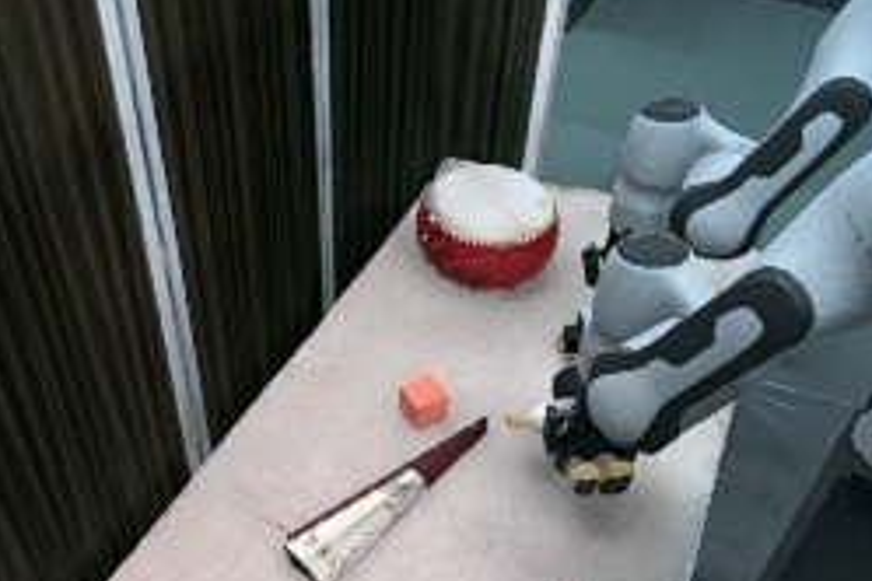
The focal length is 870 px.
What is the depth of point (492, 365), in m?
1.300
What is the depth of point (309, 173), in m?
1.720
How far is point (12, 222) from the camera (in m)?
1.046
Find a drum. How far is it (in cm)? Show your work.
Position in the image: (457, 232)
Opposite edges: (416, 229), (560, 229)
Apparent span = 560 - 416 = 144 px
True span ≈ 22.9 cm
Depth = focal length × true span / apparent span = 870 × 22.9 / 144 = 138.4 cm
